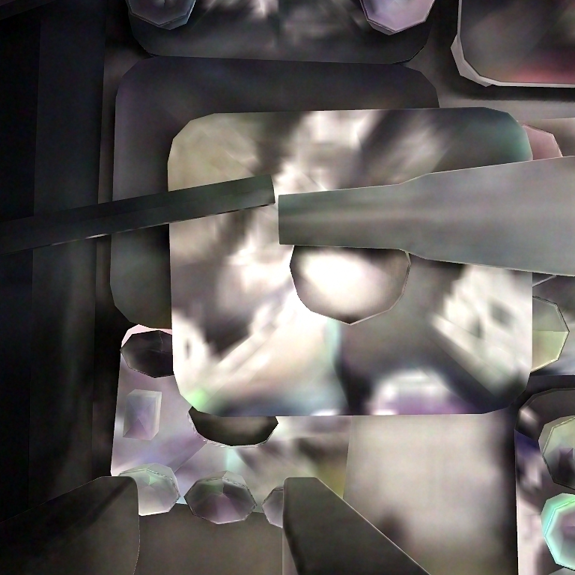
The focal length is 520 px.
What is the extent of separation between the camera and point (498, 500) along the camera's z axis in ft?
0.27

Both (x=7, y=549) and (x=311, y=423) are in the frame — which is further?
(x=311, y=423)

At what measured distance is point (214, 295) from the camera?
0.07m

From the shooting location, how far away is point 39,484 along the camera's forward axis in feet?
0.21

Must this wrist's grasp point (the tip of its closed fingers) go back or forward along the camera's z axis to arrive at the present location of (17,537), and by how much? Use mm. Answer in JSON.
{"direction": "back", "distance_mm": 20}

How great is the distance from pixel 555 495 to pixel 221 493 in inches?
1.99

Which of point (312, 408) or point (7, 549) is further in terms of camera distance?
point (312, 408)

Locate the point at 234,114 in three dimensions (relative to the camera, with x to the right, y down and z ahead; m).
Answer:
(-0.007, -0.021, 0.064)

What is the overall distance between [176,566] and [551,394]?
6.5cm

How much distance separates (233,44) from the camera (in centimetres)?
7.7

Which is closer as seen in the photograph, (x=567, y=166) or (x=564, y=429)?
(x=567, y=166)

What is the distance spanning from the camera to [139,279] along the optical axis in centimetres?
7.3

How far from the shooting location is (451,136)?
0.06 m

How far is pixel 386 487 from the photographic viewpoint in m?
0.08

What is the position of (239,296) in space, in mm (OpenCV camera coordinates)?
(-6, 1, 65)

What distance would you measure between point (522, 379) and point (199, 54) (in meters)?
0.06

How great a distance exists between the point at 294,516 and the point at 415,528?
0.04m

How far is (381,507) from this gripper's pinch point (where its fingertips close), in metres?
0.03

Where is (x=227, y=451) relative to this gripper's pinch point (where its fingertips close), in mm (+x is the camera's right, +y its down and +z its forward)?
(0, -4, 15)

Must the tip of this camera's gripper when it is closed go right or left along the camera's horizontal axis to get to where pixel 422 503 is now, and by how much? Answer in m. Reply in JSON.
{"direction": "right", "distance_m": 0.031}

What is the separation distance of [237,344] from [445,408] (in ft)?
0.09

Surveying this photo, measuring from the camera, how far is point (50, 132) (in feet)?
0.21

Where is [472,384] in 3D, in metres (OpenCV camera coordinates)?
(0.023, 0.012, 0.065)

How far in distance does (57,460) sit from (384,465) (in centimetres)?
4.8

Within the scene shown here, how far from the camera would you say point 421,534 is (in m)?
0.08
